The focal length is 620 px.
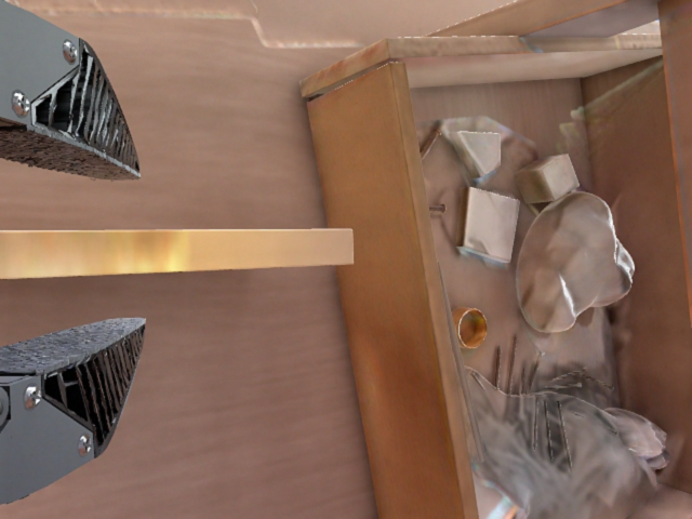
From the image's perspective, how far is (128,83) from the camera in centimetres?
32.7

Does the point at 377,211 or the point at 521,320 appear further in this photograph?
the point at 521,320

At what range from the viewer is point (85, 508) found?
31.6 cm

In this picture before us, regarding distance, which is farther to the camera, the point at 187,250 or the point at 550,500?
the point at 550,500

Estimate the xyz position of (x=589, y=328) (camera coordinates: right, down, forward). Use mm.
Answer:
(201, 57, 515)

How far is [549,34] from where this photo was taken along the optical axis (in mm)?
353

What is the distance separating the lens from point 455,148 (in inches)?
17.10

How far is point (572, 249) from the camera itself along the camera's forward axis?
17.21 inches

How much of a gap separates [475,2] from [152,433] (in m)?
0.369

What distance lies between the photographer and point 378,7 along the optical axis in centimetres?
41.5

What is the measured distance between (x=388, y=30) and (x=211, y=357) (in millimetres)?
243

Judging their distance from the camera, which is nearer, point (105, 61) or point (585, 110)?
point (105, 61)

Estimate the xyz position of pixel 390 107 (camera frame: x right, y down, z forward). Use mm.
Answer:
(22, -75, 310)

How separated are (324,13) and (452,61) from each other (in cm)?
10.1

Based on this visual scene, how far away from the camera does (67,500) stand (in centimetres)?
31.1

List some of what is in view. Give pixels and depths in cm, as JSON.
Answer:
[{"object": "wedge-shaped block", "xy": [486, 149], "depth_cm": 43.8}, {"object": "wooden offcut", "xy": [151, 250], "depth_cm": 22.3}, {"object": "flat square block", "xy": [493, 238], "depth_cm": 44.4}, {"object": "small block", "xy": [531, 181], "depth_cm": 45.6}]

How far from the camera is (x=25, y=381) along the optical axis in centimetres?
12.6

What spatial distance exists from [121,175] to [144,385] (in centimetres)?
17.4
